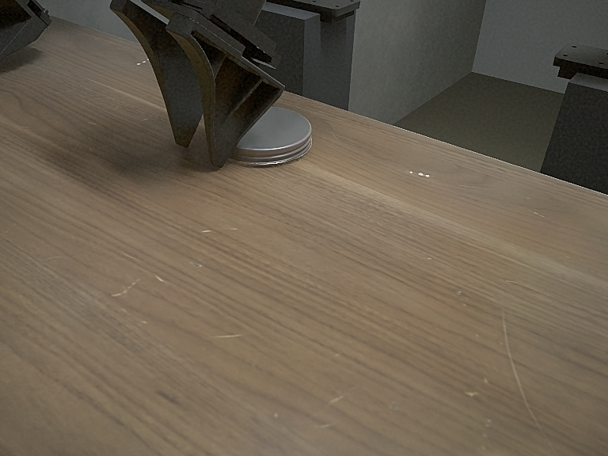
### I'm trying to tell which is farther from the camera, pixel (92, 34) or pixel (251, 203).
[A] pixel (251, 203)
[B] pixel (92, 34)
B

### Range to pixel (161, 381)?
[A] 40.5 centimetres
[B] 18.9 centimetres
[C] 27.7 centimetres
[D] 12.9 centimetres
C

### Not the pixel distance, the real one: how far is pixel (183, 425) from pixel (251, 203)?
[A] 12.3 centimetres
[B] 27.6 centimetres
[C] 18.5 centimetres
C

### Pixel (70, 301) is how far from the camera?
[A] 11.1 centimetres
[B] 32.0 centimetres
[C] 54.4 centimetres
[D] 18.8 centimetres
B

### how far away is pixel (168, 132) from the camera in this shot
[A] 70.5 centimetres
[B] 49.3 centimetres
B

